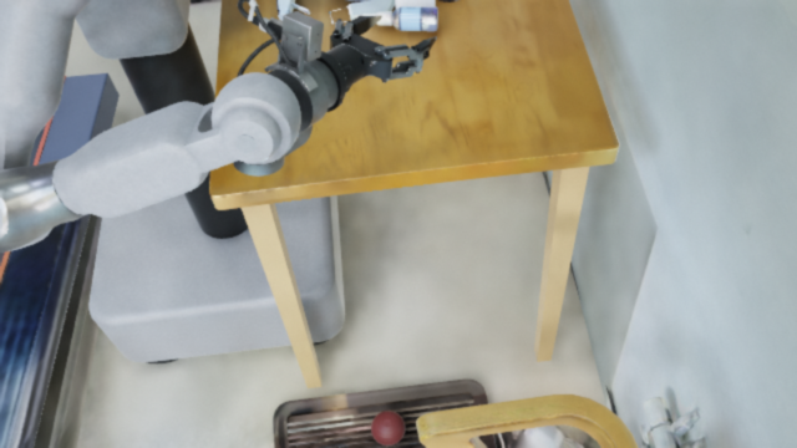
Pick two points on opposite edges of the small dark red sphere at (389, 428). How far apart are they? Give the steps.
Real size ≈ 7.0 cm
Opposite edges: (371, 428), (404, 428)
Size in pixels = 404 − 371 = 33 px
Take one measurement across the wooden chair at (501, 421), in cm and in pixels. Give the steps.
Real size ≈ 24.7 cm
Opposite edges: (415, 421), (622, 421)
Size in pixels = 622 − 415 = 207 px
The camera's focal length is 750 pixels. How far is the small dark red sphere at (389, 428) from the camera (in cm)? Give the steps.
Distance from the camera = focal length × real size / size in pixels = 750 × 7.0 / 33 = 159.1 cm
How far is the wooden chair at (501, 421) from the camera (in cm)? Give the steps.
Distance from the camera = focal length × real size / size in pixels = 750 × 24.7 / 207 = 89.5 cm
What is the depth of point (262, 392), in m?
1.685
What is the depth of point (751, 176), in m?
0.874
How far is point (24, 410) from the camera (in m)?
1.437
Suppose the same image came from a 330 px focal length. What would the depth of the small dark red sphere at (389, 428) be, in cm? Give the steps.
Distance from the camera = focal length × real size / size in pixels = 330 × 7.0 / 33 = 70.0 cm
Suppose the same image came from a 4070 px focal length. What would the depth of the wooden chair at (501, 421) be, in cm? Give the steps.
Distance from the camera = focal length × real size / size in pixels = 4070 × 24.7 / 207 = 485.6 cm
